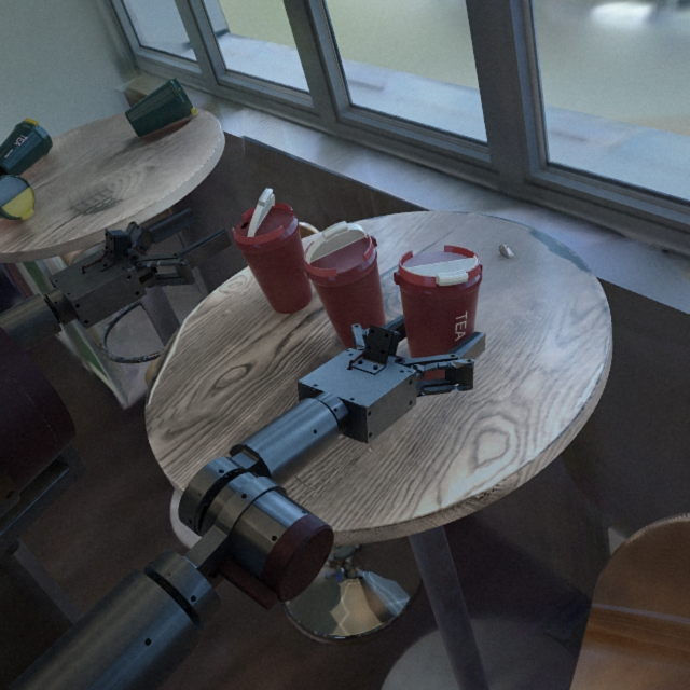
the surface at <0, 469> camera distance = 286 millimeters.
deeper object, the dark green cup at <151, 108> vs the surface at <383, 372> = The dark green cup at <151, 108>.
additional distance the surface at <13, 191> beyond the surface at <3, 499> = 1290 millimeters.
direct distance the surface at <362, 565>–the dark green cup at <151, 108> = 1175 millimeters.
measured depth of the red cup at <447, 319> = 817 millimeters.
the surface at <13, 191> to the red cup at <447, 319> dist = 1114 millimeters.
